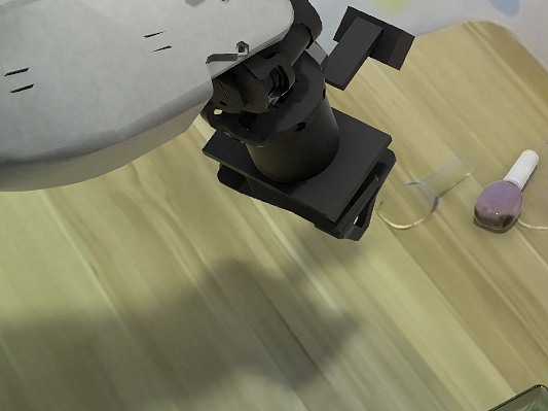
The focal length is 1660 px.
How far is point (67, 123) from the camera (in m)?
0.854
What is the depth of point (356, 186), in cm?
101.7
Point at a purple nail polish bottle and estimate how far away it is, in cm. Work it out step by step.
Pixel: (499, 201)
Opposite edges: (479, 194), (518, 214)
Size in pixels = √((518 − 479)² + (214 − 194)²) = 44 px
Physical size ≈ 3.3 cm
Distance from the camera = focal length × physical size ÷ size in pixels = 1660 × 3.3 ÷ 44 = 124.5 cm
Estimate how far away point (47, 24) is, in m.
0.860
